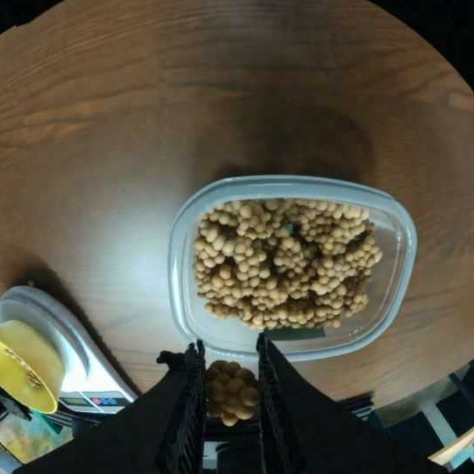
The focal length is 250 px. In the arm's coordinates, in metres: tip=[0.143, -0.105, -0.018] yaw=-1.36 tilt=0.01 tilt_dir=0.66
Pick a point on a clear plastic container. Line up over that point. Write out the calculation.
Clear plastic container: pixel (197, 321)
Spot straight below the gripper: (229, 280)
Gap right in the picture ≈ -0.021 m
Gap up in the picture ≈ -0.027 m
Picture right, in the arm's axes = (cos(yaw), sin(yaw)) = (cos(-1.36), sin(-1.36)) = (0.209, -0.978)
Picture up, in the arm's axes = (-sin(yaw), cos(yaw)) = (0.978, 0.209)
Move = gap right * picture right + gap up * picture up = -0.021 * (0.209, -0.978) + (-0.027) * (0.978, 0.209) = (-0.031, 0.015) m
Target = tip + move = (0.143, -0.105) + (-0.031, 0.015) = (0.112, -0.090) m
Distance to move = sqrt((-0.031)^2 + 0.015^2) = 0.034 m
Lined up before moving (within 0.02 m)? 0.034 >= 0.02, so no
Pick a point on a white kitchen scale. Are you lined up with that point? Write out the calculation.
White kitchen scale: pixel (103, 386)
Spot straight below the gripper: (229, 280)
Gap right in the picture ≈ -0.151 m
Gap up in the picture ≈ -0.176 m
Picture right, in the arm's axes = (cos(yaw), sin(yaw)) = (cos(-1.36), sin(-1.36)) = (0.209, -0.978)
Picture up, in the arm's axes = (-sin(yaw), cos(yaw)) = (0.978, 0.209)
Move = gap right * picture right + gap up * picture up = -0.151 * (0.209, -0.978) + (-0.176) * (0.978, 0.209) = (-0.204, 0.111) m
Target = tip + move = (0.143, -0.105) + (-0.204, 0.111) = (-0.061, 0.006) m
Distance to move = sqrt((-0.204)^2 + 0.111^2) = 0.232 m
Lined up (within 0.02 m)? 0.232 >= 0.02, so no
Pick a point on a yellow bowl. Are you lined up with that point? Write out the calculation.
Yellow bowl: pixel (31, 396)
Spot straight below the gripper: (229, 280)
Gap right in the picture ≈ -0.239 m
Gap up in the picture ≈ -0.177 m
Picture right, in the arm's axes = (cos(yaw), sin(yaw)) = (cos(-1.36), sin(-1.36)) = (0.209, -0.978)
Picture up, in the arm's axes = (-sin(yaw), cos(yaw)) = (0.978, 0.209)
Move = gap right * picture right + gap up * picture up = -0.239 * (0.209, -0.978) + (-0.177) * (0.978, 0.209) = (-0.223, 0.197) m
Target = tip + move = (0.143, -0.105) + (-0.223, 0.197) = (-0.080, 0.092) m
Distance to move = sqrt((-0.223)^2 + 0.197^2) = 0.298 m
Lined up (within 0.02 m)? 0.298 >= 0.02, so no
